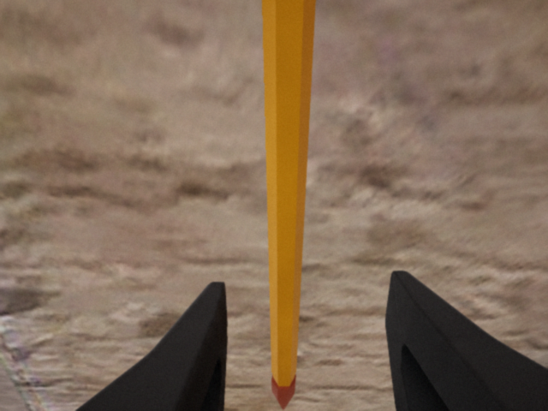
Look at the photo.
Q1. how about the yellow pencil at (286, 252), is it farther than 27 centimetres from the camera
[A] No
[B] Yes
A1. A

Q2. Compared with point (288, 265), is point (170, 365) farther from the camera?
[A] No
[B] Yes
A2. A

Q3. quick check: point (211, 351) or point (508, 383) closer to cam?
[A] point (508, 383)
[B] point (211, 351)
A3. A

Q4. Could you check if point (272, 77) is closer to the camera than 4 centimetres?
[A] Yes
[B] No
A4. B

Q5. quick check: point (452, 345) or point (441, 403) closer to cam?
[A] point (452, 345)
[B] point (441, 403)
A5. A

